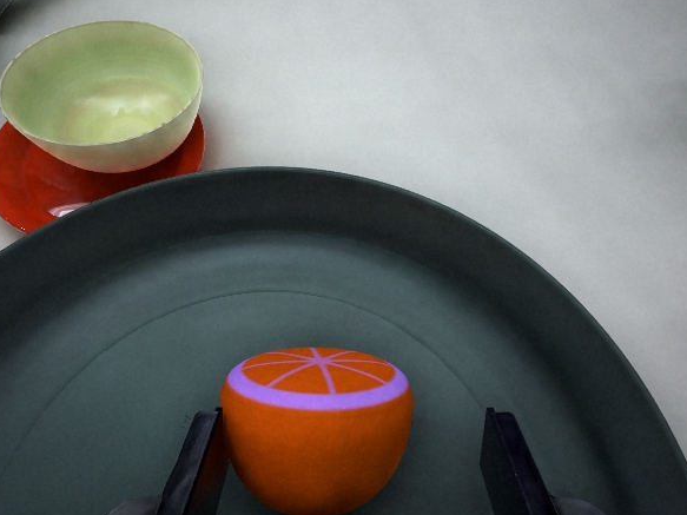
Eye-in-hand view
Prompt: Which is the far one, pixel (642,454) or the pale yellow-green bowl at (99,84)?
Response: the pale yellow-green bowl at (99,84)

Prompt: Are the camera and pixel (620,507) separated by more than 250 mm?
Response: no

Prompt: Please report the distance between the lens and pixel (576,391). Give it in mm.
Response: 169 mm

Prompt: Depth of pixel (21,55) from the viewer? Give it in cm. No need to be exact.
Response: 22 cm

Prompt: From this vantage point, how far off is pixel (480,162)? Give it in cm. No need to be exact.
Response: 24 cm

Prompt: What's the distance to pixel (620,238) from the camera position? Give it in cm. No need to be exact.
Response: 22 cm

